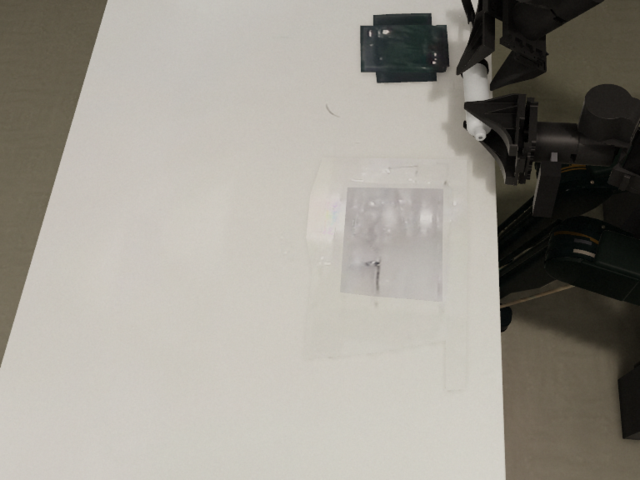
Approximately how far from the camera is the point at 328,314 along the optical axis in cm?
92.8

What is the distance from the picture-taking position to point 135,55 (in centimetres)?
115.9

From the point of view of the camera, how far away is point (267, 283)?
3.137ft

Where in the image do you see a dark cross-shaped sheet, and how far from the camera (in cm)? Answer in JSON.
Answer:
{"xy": [384, 55], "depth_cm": 111.7}

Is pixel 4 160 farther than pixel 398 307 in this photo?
Yes

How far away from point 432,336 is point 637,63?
59.34 inches

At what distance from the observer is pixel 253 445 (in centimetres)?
86.0

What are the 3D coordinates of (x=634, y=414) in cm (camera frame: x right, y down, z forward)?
(70.9, 39.4, 147.0)

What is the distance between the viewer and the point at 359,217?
0.990m

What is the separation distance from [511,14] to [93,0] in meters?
1.798

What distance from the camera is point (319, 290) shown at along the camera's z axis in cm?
94.4

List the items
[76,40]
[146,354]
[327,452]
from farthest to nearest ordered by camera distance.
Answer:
[76,40]
[146,354]
[327,452]

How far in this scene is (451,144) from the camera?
3.399 ft

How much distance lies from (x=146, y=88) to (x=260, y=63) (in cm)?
20.2

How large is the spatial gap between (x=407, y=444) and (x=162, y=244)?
46.3 cm

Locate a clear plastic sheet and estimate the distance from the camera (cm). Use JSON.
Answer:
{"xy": [399, 292], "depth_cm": 93.5}

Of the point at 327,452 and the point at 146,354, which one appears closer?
the point at 327,452

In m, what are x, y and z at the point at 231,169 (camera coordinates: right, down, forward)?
(-0.142, -0.113, 1.044)

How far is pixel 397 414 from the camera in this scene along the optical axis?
864 millimetres
